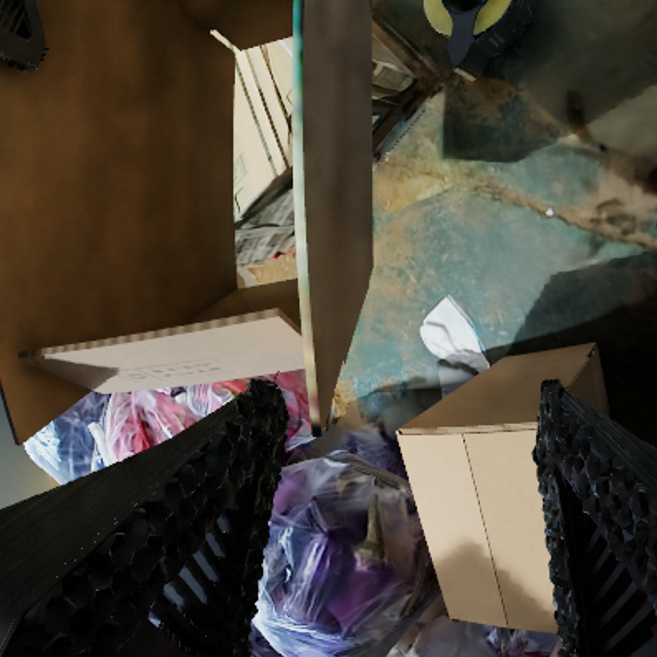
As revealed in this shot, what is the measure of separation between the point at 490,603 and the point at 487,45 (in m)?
0.67

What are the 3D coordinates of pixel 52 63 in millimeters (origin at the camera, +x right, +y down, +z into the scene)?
(-143, -119, 174)

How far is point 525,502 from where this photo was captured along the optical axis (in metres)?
0.36

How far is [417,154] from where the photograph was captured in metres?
0.64

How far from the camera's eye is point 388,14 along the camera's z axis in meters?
0.62

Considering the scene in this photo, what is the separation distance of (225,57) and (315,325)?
37.0 cm

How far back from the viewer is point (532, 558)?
0.37 meters

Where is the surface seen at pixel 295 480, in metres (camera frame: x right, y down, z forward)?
(-0.054, 0.230, 0.674)

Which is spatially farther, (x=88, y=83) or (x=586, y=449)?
(x=88, y=83)

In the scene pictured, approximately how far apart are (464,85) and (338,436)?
667 mm

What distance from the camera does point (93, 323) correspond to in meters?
0.24

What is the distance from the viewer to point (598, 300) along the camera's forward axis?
51.1 cm

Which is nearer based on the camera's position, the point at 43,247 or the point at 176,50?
the point at 43,247

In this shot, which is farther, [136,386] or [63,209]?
[136,386]

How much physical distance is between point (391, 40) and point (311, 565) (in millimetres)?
783

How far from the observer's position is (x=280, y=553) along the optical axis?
1.900 feet

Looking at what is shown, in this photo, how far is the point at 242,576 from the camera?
3.07 inches
